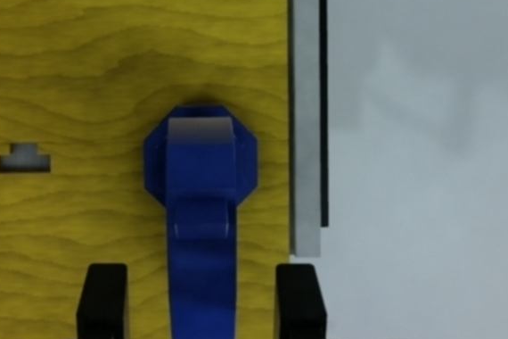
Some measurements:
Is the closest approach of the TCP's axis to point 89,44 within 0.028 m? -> no
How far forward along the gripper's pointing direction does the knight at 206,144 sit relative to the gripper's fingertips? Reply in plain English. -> 0.016 m.
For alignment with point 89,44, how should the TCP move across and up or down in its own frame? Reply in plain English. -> You'd move 0.030 m to the left and 0.030 m up.
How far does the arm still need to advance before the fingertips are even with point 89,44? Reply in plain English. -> About 0.074 m, forward only.
